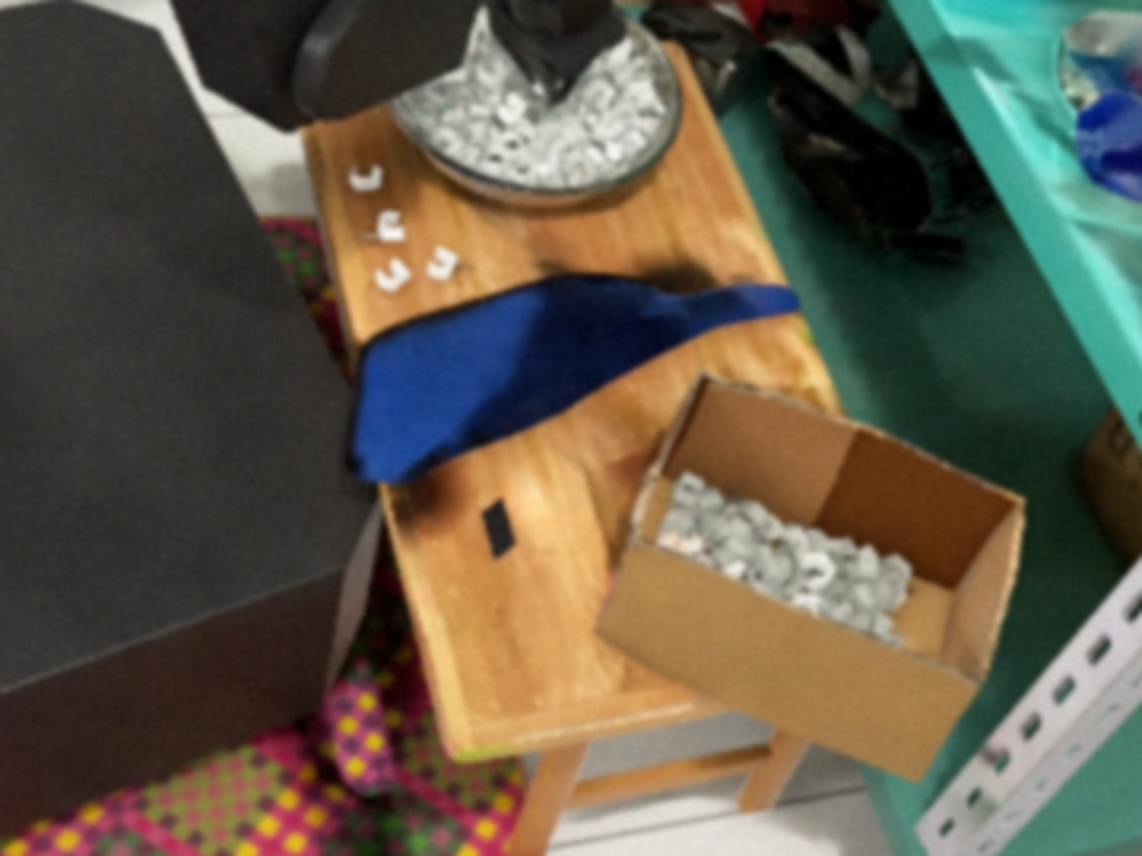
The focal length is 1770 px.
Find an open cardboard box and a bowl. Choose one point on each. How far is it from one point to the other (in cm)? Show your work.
Open cardboard box: pixel (962, 575), depth ≈ 120.1 cm
Bowl: pixel (667, 77), depth ≈ 144.6 cm
Gap across the image ≈ 39.9 cm
Depth gap = 144.6 - 120.1 = 24.5 cm
Total distance = √(gap across the image² + depth gap²) = √(39.9² + 24.5²) = 46.8 cm
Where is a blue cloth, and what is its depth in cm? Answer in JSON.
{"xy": [537, 363], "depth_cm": 127.6}
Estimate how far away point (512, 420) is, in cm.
123.8
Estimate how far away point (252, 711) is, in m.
1.296
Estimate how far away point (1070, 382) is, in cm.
153.1
